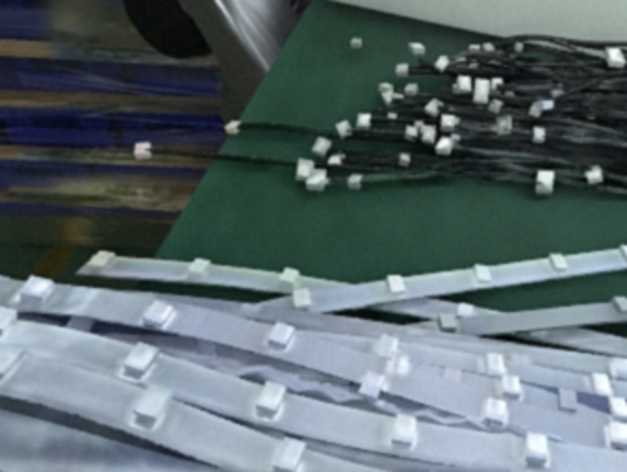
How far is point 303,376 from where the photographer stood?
14.2 centimetres

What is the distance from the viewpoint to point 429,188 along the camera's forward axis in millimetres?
232

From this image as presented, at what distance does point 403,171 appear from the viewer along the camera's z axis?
23.5 cm

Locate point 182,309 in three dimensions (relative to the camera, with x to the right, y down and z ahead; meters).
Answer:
(-0.029, 0.018, 0.154)

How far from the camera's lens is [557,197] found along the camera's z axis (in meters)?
0.223

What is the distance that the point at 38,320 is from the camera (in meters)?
0.153

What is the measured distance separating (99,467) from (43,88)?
3.480 feet

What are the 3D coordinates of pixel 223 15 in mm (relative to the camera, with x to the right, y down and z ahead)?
(-67, -182, 553)

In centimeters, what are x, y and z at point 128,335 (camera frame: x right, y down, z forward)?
(-4.0, 2.3, 15.1)

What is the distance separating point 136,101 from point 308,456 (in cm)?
98.8

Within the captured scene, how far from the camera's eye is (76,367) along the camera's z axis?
0.128m

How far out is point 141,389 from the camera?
4.95 inches

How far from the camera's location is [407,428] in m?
0.123

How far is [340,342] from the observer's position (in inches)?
6.08
